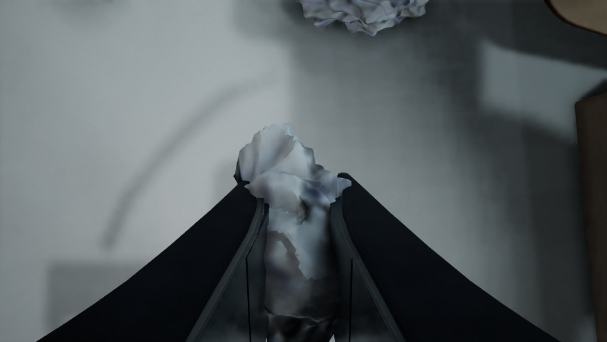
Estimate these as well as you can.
How far are the spot at <33, 35> and the spot at <284, 118> from each other (inches)?
Answer:
3.1 in
Estimate the distance from the camera to the spot at <284, 118>. In inches, please.
Answer:
8.5 in
Which is farther from the spot the photo was taken from, the spot at <211, 222> or the spot at <33, 35>?
Answer:
The spot at <33, 35>
How far is the spot at <539, 195> located from the spot at <479, 122> (inches)?
Answer:
1.1 in
